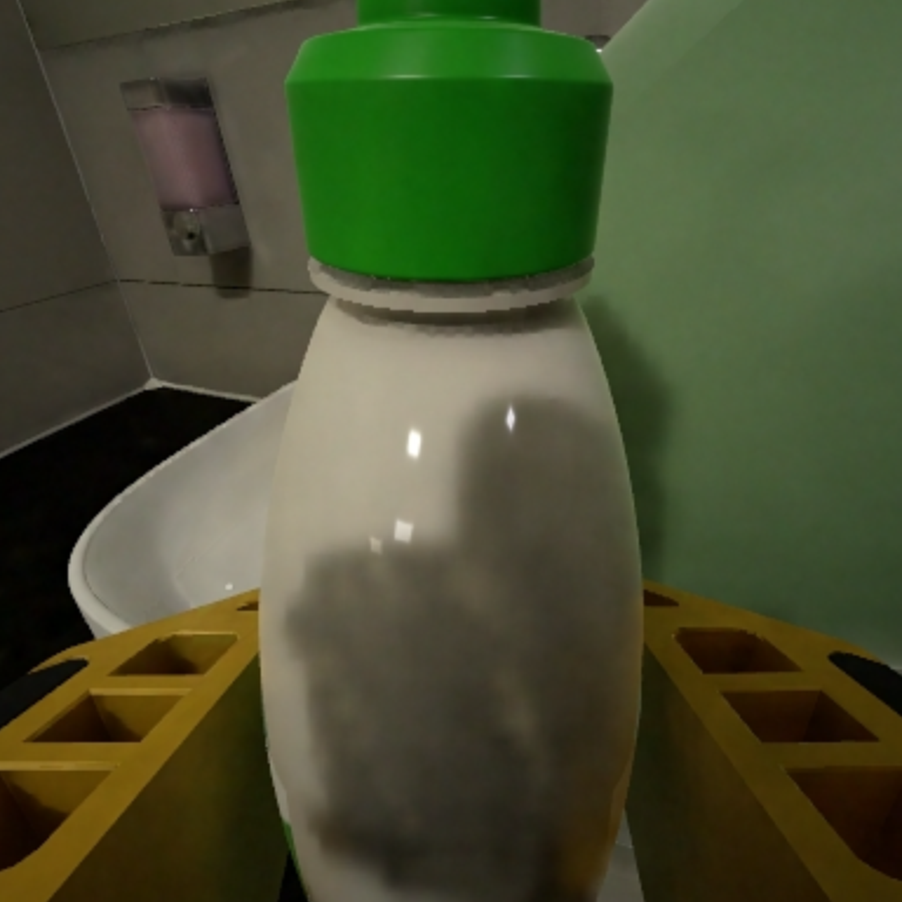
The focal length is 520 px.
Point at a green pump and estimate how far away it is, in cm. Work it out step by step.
Location: (426, 156)
Opposite edges: (298, 54), (598, 54)
Size in the image = 598 - 298 = 300 px
Actual size: about 2.3 cm
Depth = focal length * actual size / size in the image = 520 * 2.3 / 300 = 4.0 cm
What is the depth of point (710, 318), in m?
0.12
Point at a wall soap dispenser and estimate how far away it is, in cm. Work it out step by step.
Location: (193, 165)
Opposite edges: (152, 181), (227, 160)
Size in the image = sqrt((227 - 152)^2 + (181 - 160)^2) = 78 px
Actual size: about 7.8 cm
Depth = focal length * actual size / size in the image = 520 * 7.8 / 78 = 52.0 cm
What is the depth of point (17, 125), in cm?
60.4
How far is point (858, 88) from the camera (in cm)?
10.2
